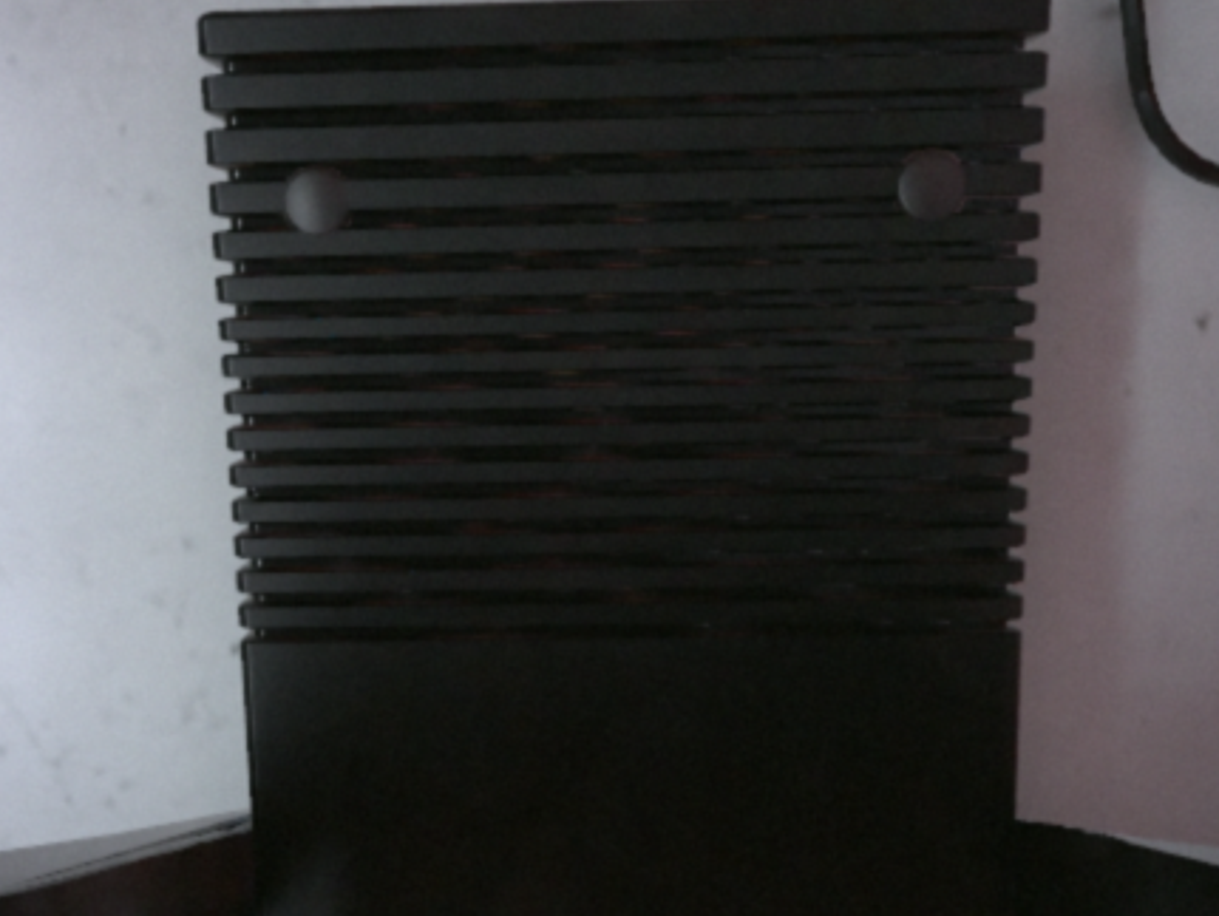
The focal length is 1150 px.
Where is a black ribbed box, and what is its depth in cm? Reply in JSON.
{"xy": [625, 744], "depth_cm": 9.9}
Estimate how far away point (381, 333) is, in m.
0.094
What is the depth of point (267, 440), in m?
0.096
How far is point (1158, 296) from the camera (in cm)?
13.0
